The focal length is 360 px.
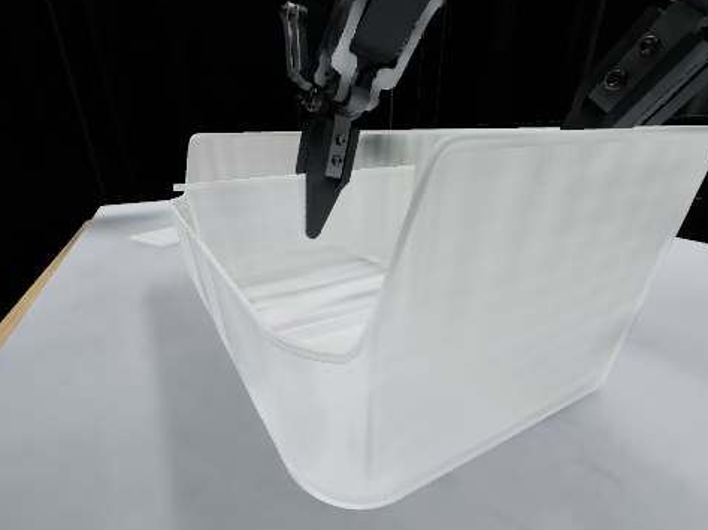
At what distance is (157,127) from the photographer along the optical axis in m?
1.35

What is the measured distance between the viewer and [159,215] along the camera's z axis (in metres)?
0.43

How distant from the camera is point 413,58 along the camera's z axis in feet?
5.05

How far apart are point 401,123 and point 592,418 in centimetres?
163.2

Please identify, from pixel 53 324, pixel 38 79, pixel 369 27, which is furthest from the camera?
pixel 38 79

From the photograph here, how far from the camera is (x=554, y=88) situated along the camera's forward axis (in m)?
1.55

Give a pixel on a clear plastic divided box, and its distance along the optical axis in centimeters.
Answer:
[453,305], 7.3 centimeters

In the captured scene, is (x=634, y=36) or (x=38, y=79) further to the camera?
(x=38, y=79)

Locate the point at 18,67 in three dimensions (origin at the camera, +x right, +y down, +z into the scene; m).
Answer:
(-1.135, -0.658, 1.144)

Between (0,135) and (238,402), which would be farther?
(0,135)

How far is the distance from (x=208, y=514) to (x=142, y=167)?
60.34 inches

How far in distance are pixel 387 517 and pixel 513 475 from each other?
0.04 m

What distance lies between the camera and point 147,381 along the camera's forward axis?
138 millimetres

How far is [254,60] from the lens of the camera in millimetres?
1393

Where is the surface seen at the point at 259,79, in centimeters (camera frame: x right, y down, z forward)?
(-38.5, -71.2, 141.7)

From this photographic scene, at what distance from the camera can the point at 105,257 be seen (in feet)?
0.93

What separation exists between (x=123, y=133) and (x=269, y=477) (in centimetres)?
155.2

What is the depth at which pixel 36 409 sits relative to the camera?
0.12 meters
